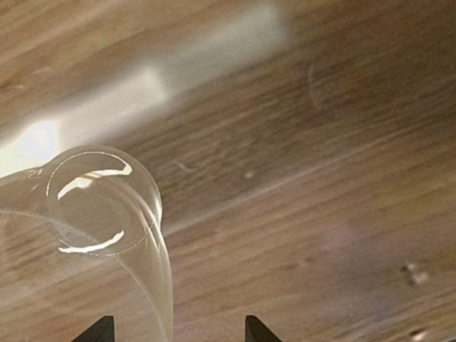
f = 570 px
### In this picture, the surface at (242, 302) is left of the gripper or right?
Right.

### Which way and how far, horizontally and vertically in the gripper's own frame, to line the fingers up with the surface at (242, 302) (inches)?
Right: 1.1 in, down: 2.2 in.

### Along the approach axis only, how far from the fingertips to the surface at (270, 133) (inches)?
Approx. 3.8 in.

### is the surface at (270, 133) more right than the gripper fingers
Yes.

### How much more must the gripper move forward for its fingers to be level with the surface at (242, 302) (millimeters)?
Approx. 97 mm.

